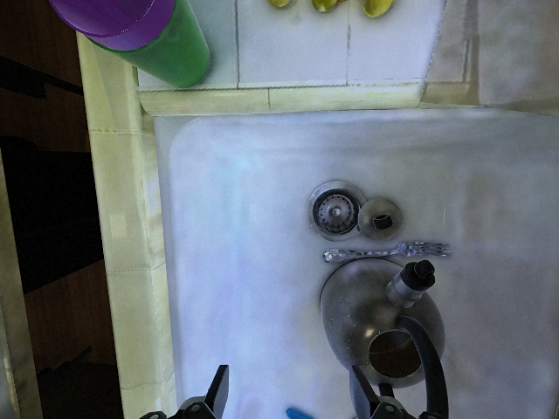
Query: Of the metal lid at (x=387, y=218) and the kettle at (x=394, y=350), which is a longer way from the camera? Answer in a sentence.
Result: Of the metal lid at (x=387, y=218) and the kettle at (x=394, y=350), the camera is farther from the kettle.
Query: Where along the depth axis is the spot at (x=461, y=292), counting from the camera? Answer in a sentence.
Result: From the viewpoint of this photo, the spot at (x=461, y=292) is 0.389 metres away.
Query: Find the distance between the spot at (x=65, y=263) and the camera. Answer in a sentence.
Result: From the lens, the spot at (x=65, y=263) is about 0.431 metres away.
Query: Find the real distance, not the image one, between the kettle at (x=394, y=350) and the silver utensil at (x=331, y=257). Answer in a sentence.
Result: A string stretched from the kettle at (x=394, y=350) to the silver utensil at (x=331, y=257) would measure 0.210 metres.
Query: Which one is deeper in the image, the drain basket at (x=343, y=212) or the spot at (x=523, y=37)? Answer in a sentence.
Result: Of the spot at (x=523, y=37) and the drain basket at (x=343, y=212), the one farther from the camera is the drain basket at (x=343, y=212).
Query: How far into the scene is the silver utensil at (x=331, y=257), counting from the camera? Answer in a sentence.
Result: The camera sees the silver utensil at (x=331, y=257) at a depth of 0.438 metres.
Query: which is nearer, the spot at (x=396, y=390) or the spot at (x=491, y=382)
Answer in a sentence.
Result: Measured from the camera, the closer of the spot at (x=396, y=390) and the spot at (x=491, y=382) is the spot at (x=491, y=382).
